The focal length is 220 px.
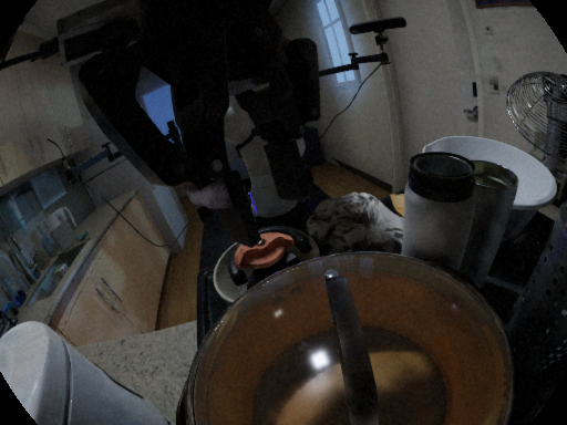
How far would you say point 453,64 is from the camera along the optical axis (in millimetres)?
1016

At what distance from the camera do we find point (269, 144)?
0.130 meters

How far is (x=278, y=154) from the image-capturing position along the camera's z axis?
0.129m

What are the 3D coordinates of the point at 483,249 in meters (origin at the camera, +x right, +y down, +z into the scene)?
(0.225, 0.042, 0.179)

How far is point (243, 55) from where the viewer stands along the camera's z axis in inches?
3.42

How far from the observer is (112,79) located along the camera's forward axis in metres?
0.049

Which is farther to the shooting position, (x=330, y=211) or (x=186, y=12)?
(x=330, y=211)

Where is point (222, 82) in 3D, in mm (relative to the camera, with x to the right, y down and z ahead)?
(-24, -51, 76)

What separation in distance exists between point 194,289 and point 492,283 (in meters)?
1.920

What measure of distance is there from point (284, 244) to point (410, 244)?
125 millimetres

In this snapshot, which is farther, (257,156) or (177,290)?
(177,290)

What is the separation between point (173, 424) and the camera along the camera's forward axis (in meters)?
0.205

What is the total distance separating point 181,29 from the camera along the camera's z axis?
0.205 ft

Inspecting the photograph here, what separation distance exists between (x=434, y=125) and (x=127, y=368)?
2.235 metres

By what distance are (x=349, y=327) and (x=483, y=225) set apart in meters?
0.201

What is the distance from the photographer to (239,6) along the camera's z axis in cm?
7.8

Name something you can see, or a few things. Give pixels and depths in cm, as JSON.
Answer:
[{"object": "white bottle", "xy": [445, 205], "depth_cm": 14.2}, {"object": "cookware", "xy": [264, 255], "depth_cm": 21.4}]

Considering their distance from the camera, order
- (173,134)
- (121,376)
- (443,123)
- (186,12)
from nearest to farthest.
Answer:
(186,12)
(121,376)
(173,134)
(443,123)
